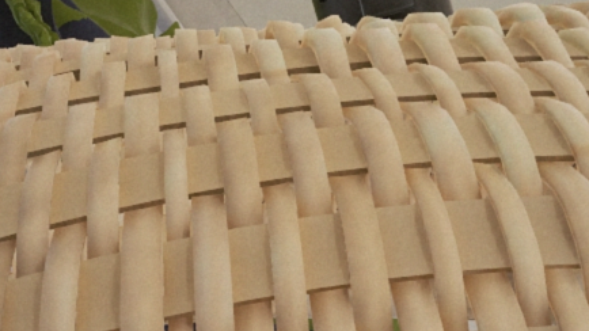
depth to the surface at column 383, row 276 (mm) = 98
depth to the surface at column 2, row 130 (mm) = 128
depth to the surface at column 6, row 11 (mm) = 650
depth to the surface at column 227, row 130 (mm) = 117
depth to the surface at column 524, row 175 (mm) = 109
